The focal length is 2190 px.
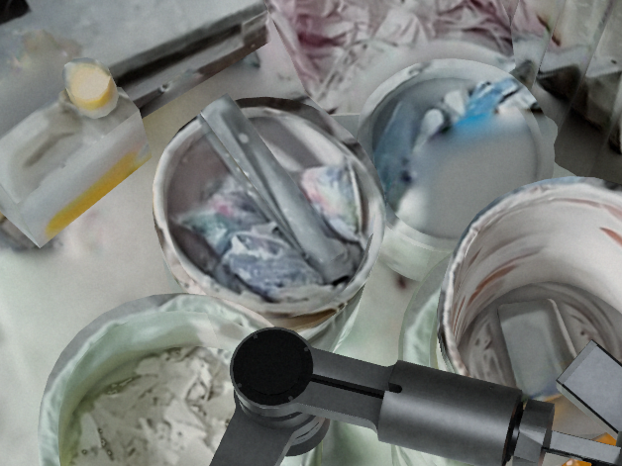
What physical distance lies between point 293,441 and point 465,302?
0.668 meters

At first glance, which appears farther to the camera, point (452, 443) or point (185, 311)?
point (185, 311)

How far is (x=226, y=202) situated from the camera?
97.26 inches

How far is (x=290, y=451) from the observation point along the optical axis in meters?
1.640

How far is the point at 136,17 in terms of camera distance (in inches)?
103.97

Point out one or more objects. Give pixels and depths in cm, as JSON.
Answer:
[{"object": "white jerrycan", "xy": [40, 201], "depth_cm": 246.6}]

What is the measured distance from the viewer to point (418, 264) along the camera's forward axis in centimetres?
267.3

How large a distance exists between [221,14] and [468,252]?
622 millimetres

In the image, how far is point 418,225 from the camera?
2583 mm

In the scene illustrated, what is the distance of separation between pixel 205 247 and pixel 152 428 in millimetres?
242

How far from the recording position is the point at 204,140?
2.511 metres

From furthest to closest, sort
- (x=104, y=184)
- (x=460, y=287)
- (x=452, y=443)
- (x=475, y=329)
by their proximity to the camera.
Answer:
(x=104, y=184) → (x=475, y=329) → (x=460, y=287) → (x=452, y=443)

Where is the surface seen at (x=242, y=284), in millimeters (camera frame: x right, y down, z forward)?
(-76, 57, 2413)

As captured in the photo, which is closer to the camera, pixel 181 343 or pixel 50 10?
pixel 181 343

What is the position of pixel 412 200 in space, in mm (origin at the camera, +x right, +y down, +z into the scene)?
(120, -39, 2595)

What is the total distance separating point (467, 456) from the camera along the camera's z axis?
1.524m

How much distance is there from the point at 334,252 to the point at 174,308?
278 mm

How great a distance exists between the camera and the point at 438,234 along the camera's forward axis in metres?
2.579
